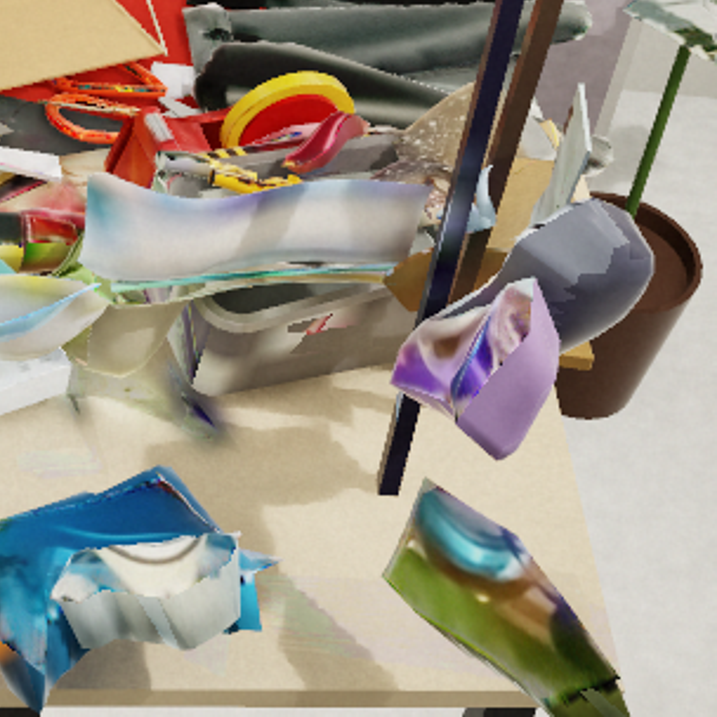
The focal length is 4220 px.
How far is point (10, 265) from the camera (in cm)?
304.1
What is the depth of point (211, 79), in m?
3.227
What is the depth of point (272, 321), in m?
2.929
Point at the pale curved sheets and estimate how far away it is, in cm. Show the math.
Position in the image: (329, 218)
Edge pixels: (85, 225), (414, 234)
Size in the image = sqrt((414 - 85)**2 + (234 - 225)**2) = 329 px
Actual size ~ 23.4 cm
Distance from the camera = focal length * actual size / size in the image = 4220 * 23.4 / 329 = 300.1 cm
